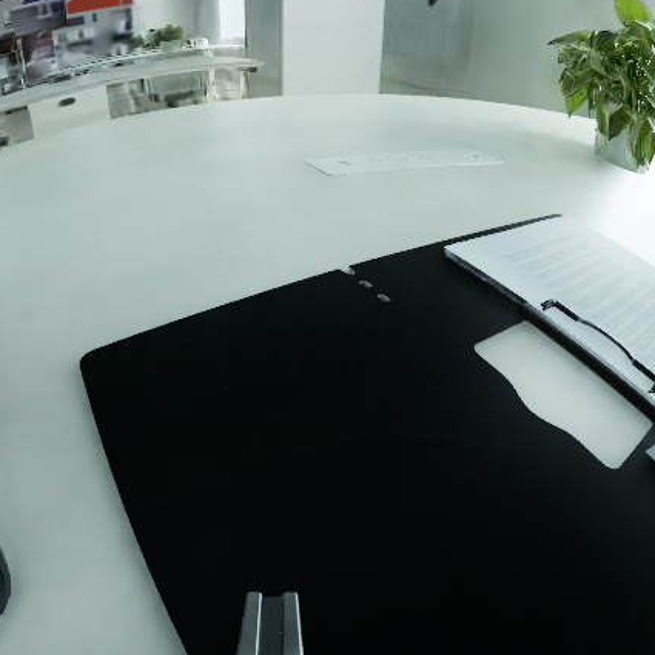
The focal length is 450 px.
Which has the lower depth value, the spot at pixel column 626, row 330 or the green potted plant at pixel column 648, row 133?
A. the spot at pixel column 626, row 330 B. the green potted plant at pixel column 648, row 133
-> A
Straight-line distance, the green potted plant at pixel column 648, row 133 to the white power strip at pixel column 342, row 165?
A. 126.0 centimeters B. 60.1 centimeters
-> B
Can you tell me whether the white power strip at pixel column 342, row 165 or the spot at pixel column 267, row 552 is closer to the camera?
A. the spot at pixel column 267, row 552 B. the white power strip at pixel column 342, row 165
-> A
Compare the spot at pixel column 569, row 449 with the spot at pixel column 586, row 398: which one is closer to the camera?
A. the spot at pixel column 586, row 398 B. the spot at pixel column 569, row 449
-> B
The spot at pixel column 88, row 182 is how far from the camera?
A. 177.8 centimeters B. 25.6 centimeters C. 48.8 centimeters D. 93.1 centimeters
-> C
